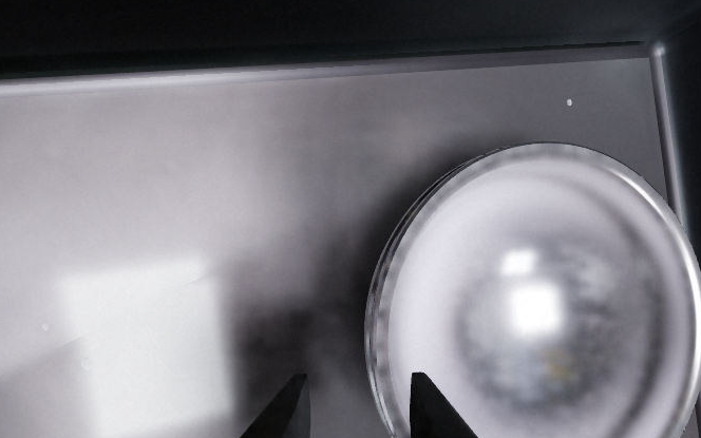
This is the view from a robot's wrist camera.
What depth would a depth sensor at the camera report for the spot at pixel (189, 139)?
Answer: about 17.8cm
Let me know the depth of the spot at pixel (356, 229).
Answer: about 19.0cm
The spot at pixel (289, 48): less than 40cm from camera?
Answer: yes
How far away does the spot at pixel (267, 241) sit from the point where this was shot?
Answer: about 18.2cm
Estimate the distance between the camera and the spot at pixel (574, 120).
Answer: about 21.8cm
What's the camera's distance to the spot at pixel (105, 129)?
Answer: about 17.2cm
